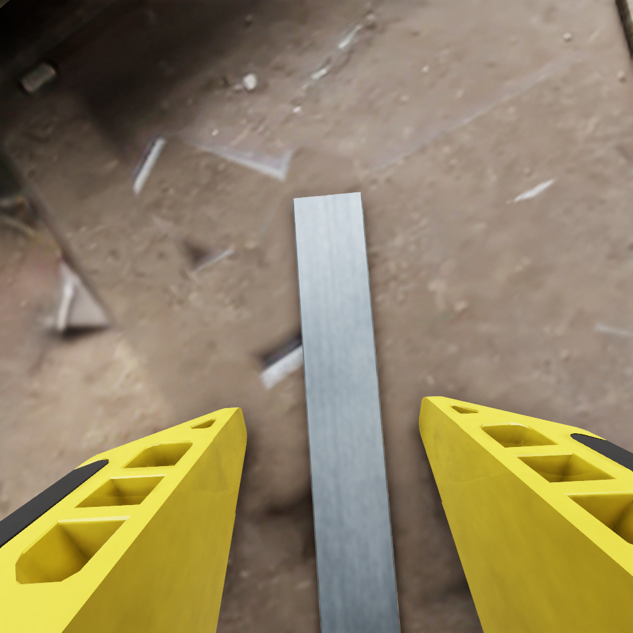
The spot at (x=152, y=627) sits 0.044m from the camera.
The depth of the spot at (x=152, y=258) is 0.105m.
The grey metal strip located at (x=327, y=226) lies at roughly 0.099m from the camera.
In this image, the depth of the spot at (x=101, y=157) is roughly 0.110m.
The camera sees the spot at (x=192, y=130) at a depth of 0.109m.
The image puts the spot at (x=253, y=193) at a depth of 0.105m.
Between the grey metal strip located at (x=327, y=226) and the spot at (x=192, y=130), the distance is 0.065m.
The distance from the camera to the spot at (x=234, y=102) is 0.109m.
